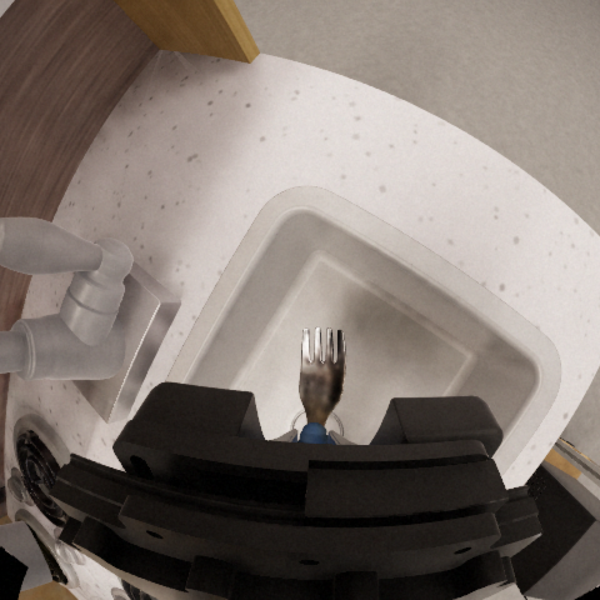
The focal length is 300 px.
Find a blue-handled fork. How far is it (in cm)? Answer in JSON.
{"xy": [329, 386], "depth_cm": 15.6}
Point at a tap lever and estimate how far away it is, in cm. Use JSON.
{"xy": [25, 244], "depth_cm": 7.5}
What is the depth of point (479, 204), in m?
0.127
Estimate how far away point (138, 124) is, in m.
0.176
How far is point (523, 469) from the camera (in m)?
0.115
